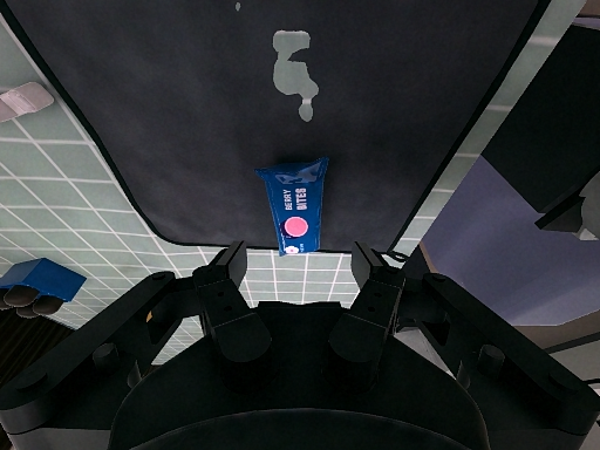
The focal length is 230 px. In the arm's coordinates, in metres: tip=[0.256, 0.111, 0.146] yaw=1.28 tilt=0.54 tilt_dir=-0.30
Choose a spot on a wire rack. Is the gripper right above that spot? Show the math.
Wire rack: at (24, 95)
Spot straight below the gripper: (299, 200)
Gap right in the image ≈ -0.173 m
Gap up in the image ≈ 0.073 m
Image right, in the arm's axes = (cos(yaw), sin(yaw)) = (cos(1.28), sin(1.28)) = (0.287, 0.958)
Image up, in the arm's axes = (-sin(yaw), cos(yaw)) = (-0.958, 0.287)
Move = gap right · image right + gap up · image up = -0.173 · (0.287, 0.958) + 0.073 · (-0.958, 0.287) = (-0.120, -0.145) m
Goal = tip + move = (0.256, 0.111) + (-0.120, -0.145) = (0.136, -0.034) m
Distance to move = √((-0.120)² + (-0.145)²) = 0.188 m
Lined up (within 0.02 m)? 0.188 ≥ 0.02, so no
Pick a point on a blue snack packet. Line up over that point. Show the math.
Blue snack packet: at (293, 202)
Spot straight below the gripper: (299, 200)
Gap right in the image ≈ -0.006 m
Gap up in the image ≈ -0.002 m
Image right, in the arm's axes = (cos(yaw), sin(yaw)) = (cos(1.28), sin(1.28)) = (0.287, 0.958)
Image up, in the arm's axes = (-sin(yaw), cos(yaw)) = (-0.958, 0.287)
Move = gap right · image right + gap up · image up = -0.006 · (0.287, 0.958) + (-0.002) · (-0.958, 0.287) = (0.000, -0.006) m
Goal = tip + move = (0.256, 0.111) + (0.000, -0.006) = (0.256, 0.105) m
Distance to move = √(0.000² + (-0.006)²) = 0.006 m
Lined up already (within 0.02 m)? 0.006 < 0.02, so yes
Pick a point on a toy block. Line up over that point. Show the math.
Toy block: at (48, 277)
Spot straight below the gripper: (299, 200)
Gap right in the image ≈ -0.343 m
Gap up in the image ≈ -0.155 m
Image right, in the arm's axes = (cos(yaw), sin(yaw)) = (cos(1.28), sin(1.28)) = (0.287, 0.958)
Image up, in the arm's axes = (-sin(yaw), cos(yaw)) = (-0.958, 0.287)
Move = gap right · image right + gap up · image up = -0.343 · (0.287, 0.958) + (-0.155) · (-0.958, 0.287) = (0.050, -0.373) m
Goal = tip + move = (0.256, 0.111) + (0.050, -0.373) = (0.306, -0.262) m
Distance to move = √(0.050² + (-0.373)²) = 0.376 m
Lined up already (within 0.02 m)? 0.376 ≥ 0.02, so no
